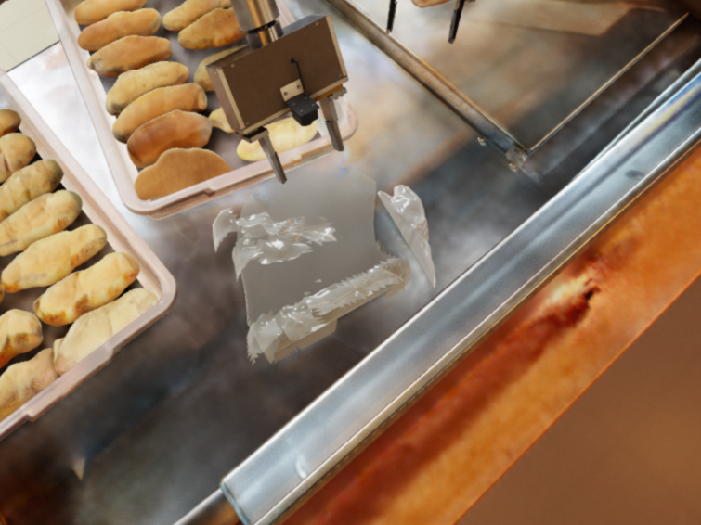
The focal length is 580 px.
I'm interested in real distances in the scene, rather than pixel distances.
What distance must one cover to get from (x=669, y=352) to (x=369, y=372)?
5.604ft

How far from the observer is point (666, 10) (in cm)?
105.4

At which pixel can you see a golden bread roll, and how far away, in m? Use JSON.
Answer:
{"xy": [188, 94], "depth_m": 0.881}

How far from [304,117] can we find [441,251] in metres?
0.317

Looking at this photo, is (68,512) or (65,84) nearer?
(68,512)

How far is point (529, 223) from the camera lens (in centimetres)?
49.3

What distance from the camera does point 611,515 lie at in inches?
66.24

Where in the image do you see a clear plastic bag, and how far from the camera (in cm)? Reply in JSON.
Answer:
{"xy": [303, 238], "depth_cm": 84.6}

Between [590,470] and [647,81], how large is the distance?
1099 millimetres

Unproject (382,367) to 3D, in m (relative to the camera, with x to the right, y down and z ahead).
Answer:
(0.021, 0.075, 0.430)

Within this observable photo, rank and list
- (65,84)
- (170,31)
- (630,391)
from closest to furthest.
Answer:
1. (65,84)
2. (170,31)
3. (630,391)

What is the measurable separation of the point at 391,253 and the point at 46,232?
19.72 inches

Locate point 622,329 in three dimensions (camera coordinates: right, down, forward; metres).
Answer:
(0.296, 0.073, 0.713)

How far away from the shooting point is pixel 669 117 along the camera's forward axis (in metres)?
0.546

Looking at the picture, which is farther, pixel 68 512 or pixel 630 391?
pixel 630 391

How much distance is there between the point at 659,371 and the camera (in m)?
1.849

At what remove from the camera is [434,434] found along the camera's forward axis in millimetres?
643

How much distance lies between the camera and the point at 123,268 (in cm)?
76.7

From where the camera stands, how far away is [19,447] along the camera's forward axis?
0.701 meters
